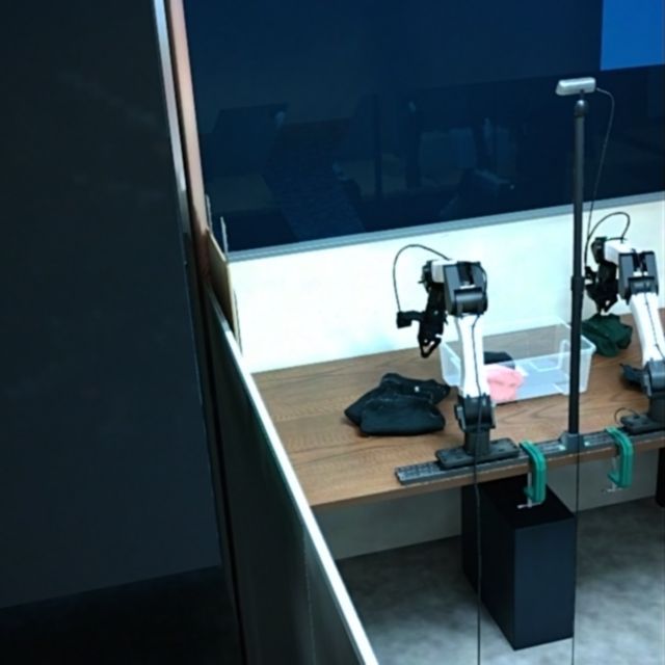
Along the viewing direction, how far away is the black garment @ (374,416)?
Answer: 2.64 meters from the camera.
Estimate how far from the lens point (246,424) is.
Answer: 1.97 meters, roughly.
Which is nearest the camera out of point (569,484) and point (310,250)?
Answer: Looks like point (310,250).
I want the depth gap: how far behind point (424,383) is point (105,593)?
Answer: By about 0.48 meters.
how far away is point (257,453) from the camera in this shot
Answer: The camera is 1.87 meters from point (257,453).
